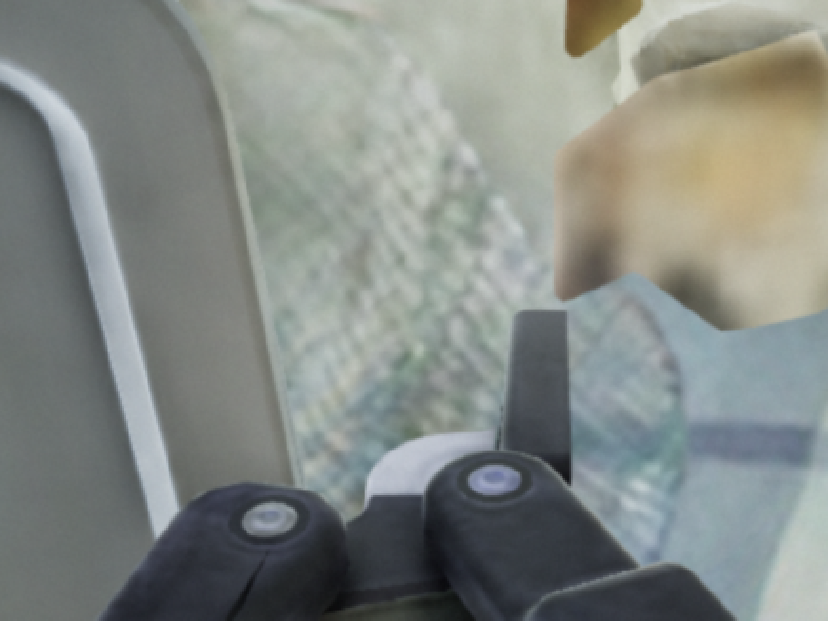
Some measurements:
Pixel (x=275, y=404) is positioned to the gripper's left.
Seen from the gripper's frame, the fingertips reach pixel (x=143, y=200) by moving 8 centimeters left, 2 centimeters up and 1 centimeter forward.
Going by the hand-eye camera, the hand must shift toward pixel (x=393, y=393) down.
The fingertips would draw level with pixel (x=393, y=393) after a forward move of 15 centimeters.
